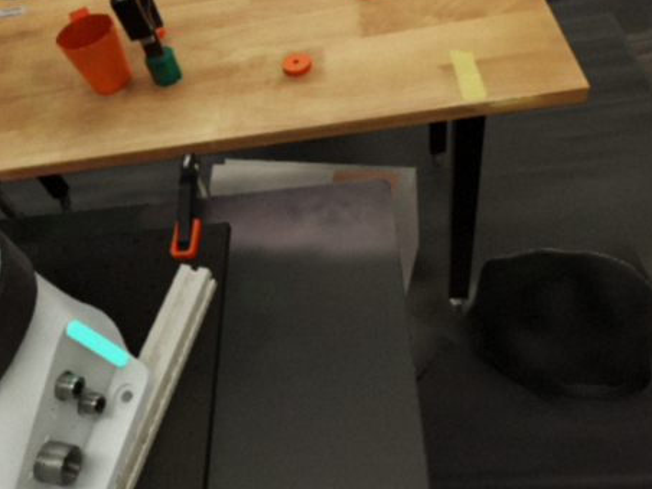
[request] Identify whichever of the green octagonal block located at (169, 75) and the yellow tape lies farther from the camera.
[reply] The green octagonal block, it's more distant.
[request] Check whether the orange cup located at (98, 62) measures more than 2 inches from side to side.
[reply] Yes.
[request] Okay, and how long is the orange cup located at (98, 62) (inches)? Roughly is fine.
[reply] That's around 4 inches.
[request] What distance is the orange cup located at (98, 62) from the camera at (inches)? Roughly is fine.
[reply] Its depth is about 28 inches.
